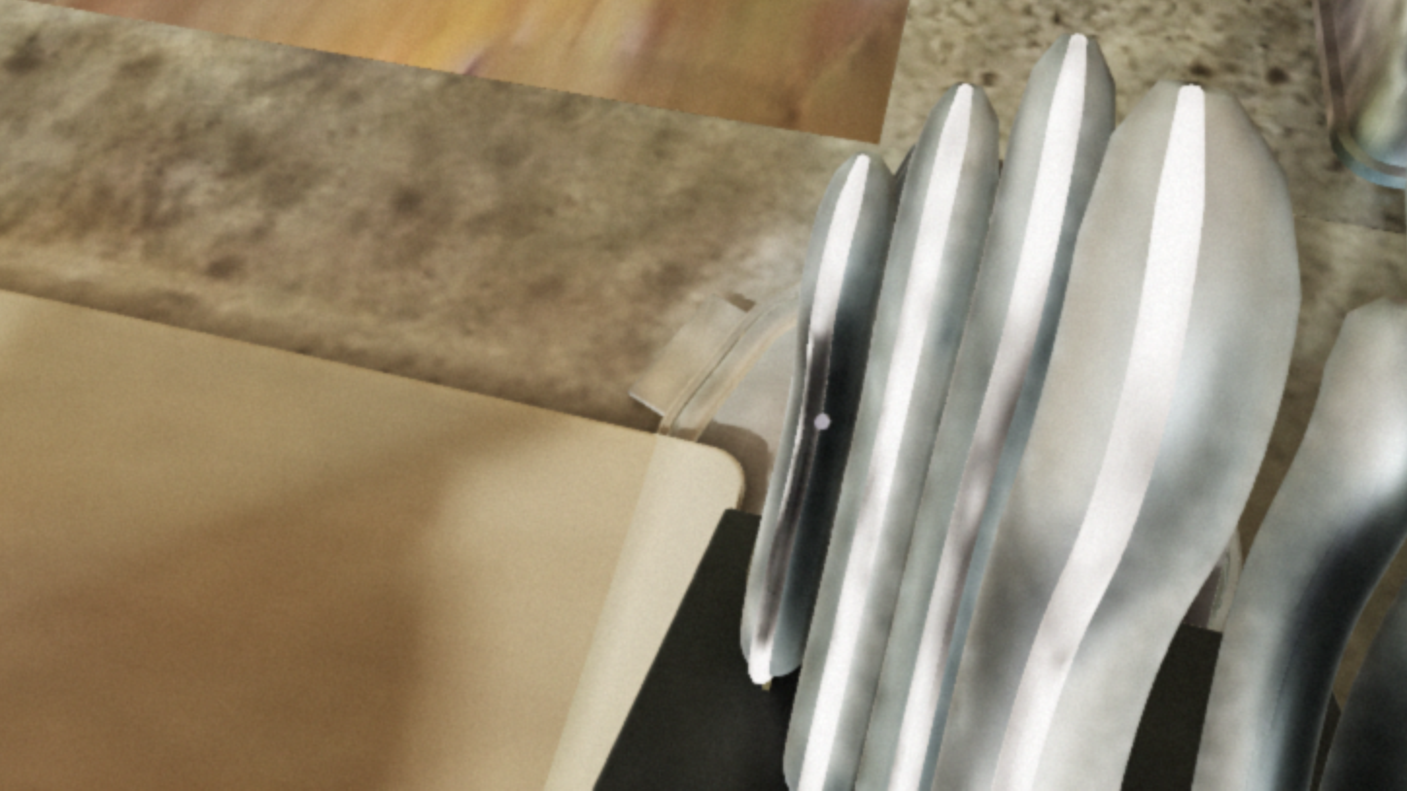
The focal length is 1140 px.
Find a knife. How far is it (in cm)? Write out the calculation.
Location: (1155, 401)
Edge pixels: (1032, 427), (1251, 487)
Apparent size = √((1251 - 1032)² + (487 - 427)²) = 227 px
True size ≈ 1.7 cm
Depth = focal length · true size / apparent size = 1140 · 1.7 / 227 = 8.5 cm
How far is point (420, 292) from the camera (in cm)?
45.4
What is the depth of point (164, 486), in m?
0.385
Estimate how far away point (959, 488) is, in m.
0.125
